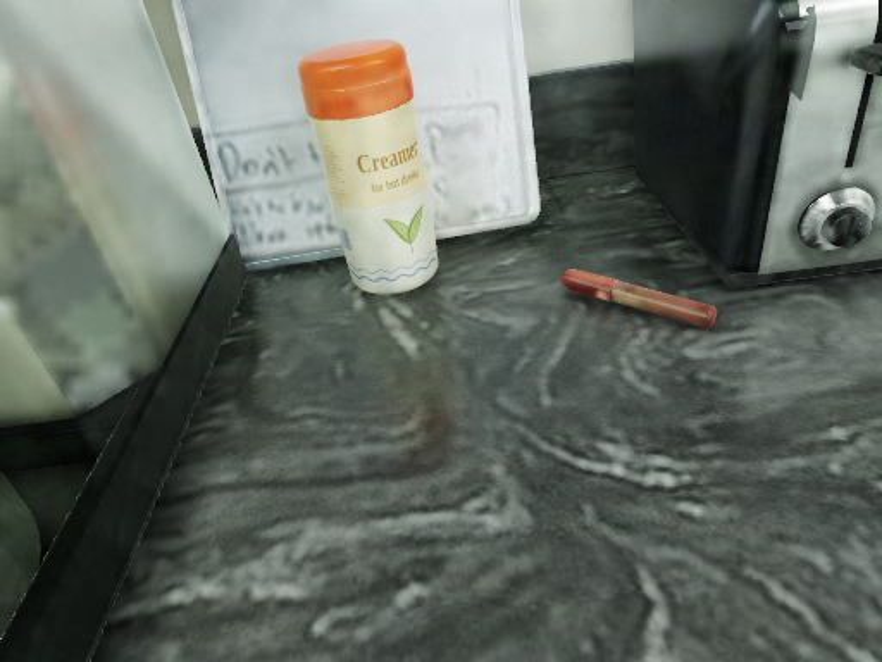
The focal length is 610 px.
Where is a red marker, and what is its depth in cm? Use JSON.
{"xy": [622, 293], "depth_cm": 41.4}
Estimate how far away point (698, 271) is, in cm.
44.6
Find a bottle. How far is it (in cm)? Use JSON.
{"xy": [371, 192], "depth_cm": 42.2}
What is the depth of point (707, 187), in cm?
42.9
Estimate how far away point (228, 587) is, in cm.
28.3
